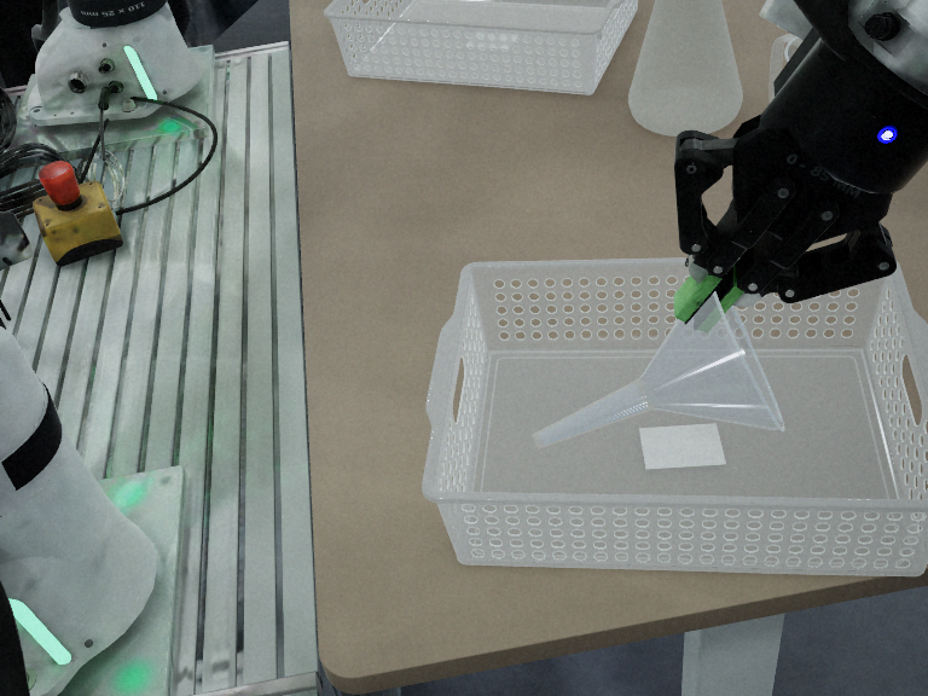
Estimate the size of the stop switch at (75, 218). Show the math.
Actual span ~ 10.6 cm
Opposite edges: (56, 162), (88, 257)
Span in the image = sqrt((88 - 56)**2 + (257 - 162)**2) = 100 px
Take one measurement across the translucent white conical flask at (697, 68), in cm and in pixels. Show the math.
Actual span ~ 8.9 cm
Opposite edges: (635, 68), (736, 68)
Span in the image = 736 - 635 = 101 px
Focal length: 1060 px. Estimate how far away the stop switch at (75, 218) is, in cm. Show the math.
Depth = focal length * actual span / span in the image = 1060 * 10.6 / 100 = 112.4 cm
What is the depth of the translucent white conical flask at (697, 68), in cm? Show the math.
Depth = focal length * actual span / span in the image = 1060 * 8.9 / 101 = 93.4 cm
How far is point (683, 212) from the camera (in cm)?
53.3
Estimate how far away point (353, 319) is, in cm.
81.7
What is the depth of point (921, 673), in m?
1.50
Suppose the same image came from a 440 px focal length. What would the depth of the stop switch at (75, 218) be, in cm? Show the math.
Depth = focal length * actual span / span in the image = 440 * 10.6 / 100 = 46.6 cm
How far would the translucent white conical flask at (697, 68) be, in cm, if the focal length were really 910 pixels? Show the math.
Depth = focal length * actual span / span in the image = 910 * 8.9 / 101 = 80.2 cm
